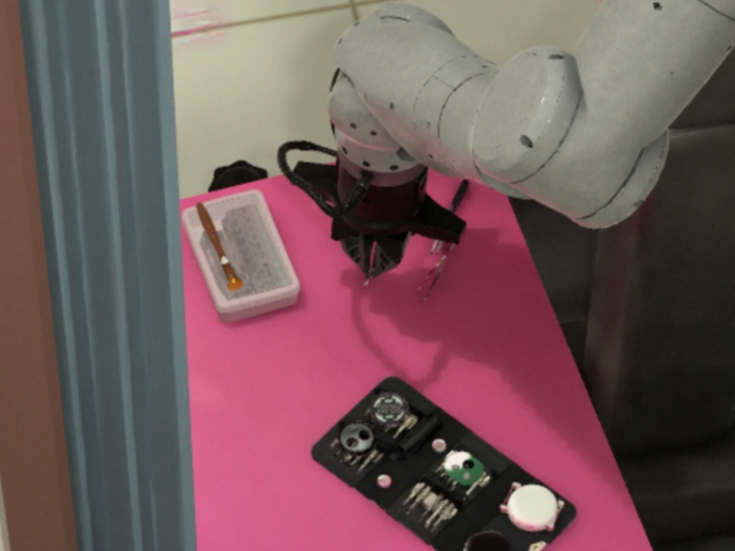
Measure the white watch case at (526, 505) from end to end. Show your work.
Real size ~ 4.5 cm
Endpoints: (506, 495), (555, 519)
Apparent size = sqrt((555 - 506)**2 + (519 - 495)**2) = 55 px
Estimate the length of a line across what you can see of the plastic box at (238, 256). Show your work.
Real size ~ 7.6 cm
Endpoints: (201, 271), (281, 239)
Apparent size = sqrt((281 - 201)**2 + (271 - 239)**2) = 86 px
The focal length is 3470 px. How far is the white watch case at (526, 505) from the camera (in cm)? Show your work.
Distance from the camera = focal length * real size / apparent size = 3470 * 4.5 / 55 = 283.9 cm
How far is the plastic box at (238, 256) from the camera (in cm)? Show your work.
Distance from the camera = focal length * real size / apparent size = 3470 * 7.6 / 86 = 306.7 cm
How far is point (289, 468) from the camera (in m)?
2.883
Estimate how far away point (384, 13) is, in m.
2.722
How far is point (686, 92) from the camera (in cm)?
237.0
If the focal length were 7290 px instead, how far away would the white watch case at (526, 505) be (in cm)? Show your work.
Distance from the camera = focal length * real size / apparent size = 7290 * 4.5 / 55 = 596.5 cm
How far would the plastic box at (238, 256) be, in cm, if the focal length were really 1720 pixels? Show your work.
Distance from the camera = focal length * real size / apparent size = 1720 * 7.6 / 86 = 152.0 cm
